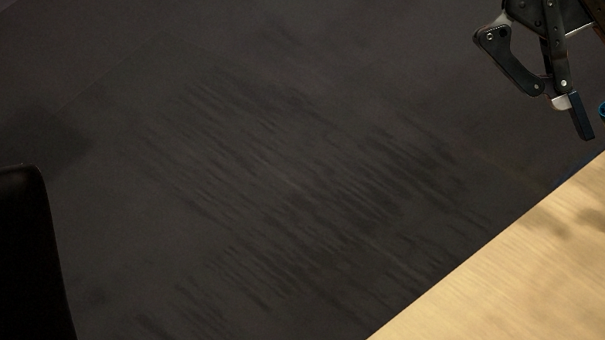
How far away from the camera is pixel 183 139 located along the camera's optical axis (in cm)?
316.5

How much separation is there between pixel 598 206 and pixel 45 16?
184.3 centimetres

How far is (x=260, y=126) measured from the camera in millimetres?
3135

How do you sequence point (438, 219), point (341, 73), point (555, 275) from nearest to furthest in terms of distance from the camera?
point (555, 275) → point (438, 219) → point (341, 73)

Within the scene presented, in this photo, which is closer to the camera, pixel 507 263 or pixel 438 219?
pixel 507 263

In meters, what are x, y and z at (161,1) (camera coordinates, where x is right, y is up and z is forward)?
(-0.205, 0.244, 3.412)

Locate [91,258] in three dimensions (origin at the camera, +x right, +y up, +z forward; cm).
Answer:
(-27.4, -11.5, 304.6)

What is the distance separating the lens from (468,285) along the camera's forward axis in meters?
1.734

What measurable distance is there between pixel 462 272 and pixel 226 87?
1.502m

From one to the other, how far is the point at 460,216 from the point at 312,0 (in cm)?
54.0

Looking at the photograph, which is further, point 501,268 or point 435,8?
point 435,8

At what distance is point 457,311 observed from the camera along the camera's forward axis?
5.635ft

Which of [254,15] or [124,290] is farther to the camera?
[254,15]

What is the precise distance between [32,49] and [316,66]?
0.478 metres

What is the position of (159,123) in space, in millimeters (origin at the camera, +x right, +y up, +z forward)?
(-195, 64, 3207)

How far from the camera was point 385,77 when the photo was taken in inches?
123.12

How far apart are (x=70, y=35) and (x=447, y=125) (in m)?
0.675

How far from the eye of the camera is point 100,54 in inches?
132.46

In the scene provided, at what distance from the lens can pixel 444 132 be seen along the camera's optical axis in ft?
9.876

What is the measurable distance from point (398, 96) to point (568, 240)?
4.482 ft

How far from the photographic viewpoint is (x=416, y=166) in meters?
2.980

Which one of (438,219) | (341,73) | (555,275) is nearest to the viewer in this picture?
(555,275)

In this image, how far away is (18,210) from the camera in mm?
1954
